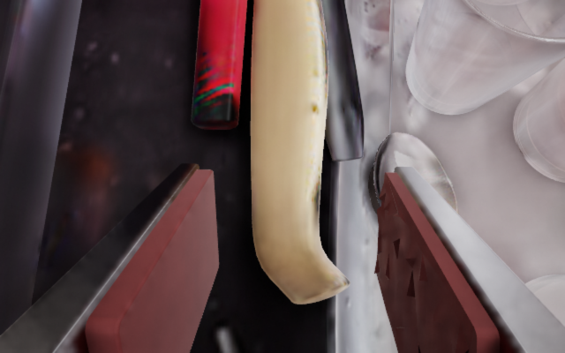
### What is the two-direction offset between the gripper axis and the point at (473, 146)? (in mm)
96 right / 27 down

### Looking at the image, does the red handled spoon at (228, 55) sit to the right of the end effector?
no

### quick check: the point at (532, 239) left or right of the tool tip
right

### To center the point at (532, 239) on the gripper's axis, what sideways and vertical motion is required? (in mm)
123 right / 70 down

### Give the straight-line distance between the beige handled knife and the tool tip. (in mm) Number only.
35

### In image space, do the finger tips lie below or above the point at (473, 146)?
below

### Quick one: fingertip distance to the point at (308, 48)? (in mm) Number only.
41

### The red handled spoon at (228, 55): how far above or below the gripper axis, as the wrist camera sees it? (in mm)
29 up

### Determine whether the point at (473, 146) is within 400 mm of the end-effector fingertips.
yes

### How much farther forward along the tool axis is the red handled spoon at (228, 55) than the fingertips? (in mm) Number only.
34

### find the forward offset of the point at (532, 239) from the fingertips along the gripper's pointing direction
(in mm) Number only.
123

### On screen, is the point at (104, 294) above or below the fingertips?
below

